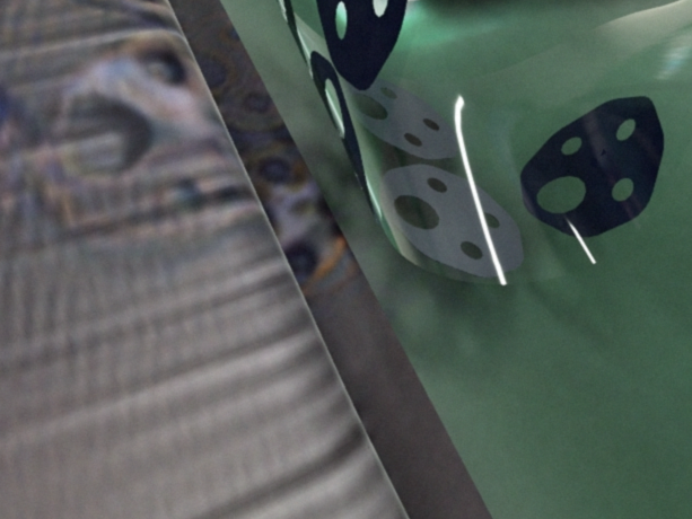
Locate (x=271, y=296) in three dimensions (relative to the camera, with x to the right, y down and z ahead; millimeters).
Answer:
(-13, 7, 101)

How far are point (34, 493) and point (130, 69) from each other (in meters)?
0.082

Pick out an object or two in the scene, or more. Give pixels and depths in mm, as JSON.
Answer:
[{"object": "clear film strip", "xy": [618, 100], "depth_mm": 186}]

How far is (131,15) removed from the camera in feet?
0.411

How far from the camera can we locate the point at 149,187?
0.107 metres

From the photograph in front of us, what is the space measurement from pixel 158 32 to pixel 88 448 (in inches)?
3.45

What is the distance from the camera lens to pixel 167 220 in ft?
0.342

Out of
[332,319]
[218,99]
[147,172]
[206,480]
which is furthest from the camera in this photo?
[218,99]

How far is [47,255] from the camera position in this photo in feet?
0.322

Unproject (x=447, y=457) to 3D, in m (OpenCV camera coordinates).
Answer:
(0.023, 0.045, 0.127)

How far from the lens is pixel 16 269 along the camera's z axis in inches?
3.79

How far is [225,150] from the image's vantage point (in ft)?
0.378

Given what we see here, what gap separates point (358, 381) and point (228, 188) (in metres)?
0.055

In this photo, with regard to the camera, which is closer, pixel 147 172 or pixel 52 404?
pixel 52 404

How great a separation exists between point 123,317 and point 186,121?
0.043m

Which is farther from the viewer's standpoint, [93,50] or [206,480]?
[93,50]

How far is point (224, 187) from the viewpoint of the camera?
11.0 cm

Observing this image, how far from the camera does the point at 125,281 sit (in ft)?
0.322
